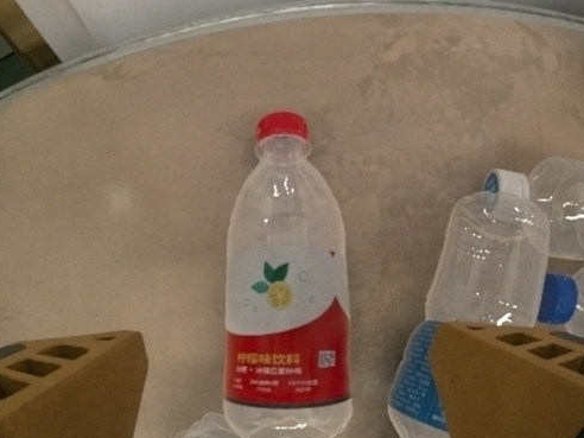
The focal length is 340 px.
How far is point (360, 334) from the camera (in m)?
0.181
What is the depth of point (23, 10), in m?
0.289
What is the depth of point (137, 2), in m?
0.327
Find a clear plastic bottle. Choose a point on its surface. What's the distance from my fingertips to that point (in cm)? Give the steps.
Where the fingertips would meet: pixel (292, 348), depth ≈ 9.2 cm
Clear plastic bottle: pixel (268, 347), depth ≈ 12.8 cm
Ahead = object depth − fingertip depth = 12.8 − 9.2 = 3.6 cm
Right of the fingertips ≈ -0.7 cm
Down from the fingertips ≈ 1.4 cm
Distance = √(ahead² + right² + down²) = √(3.6² + (-0.7)² + 1.4²) = 3.9 cm
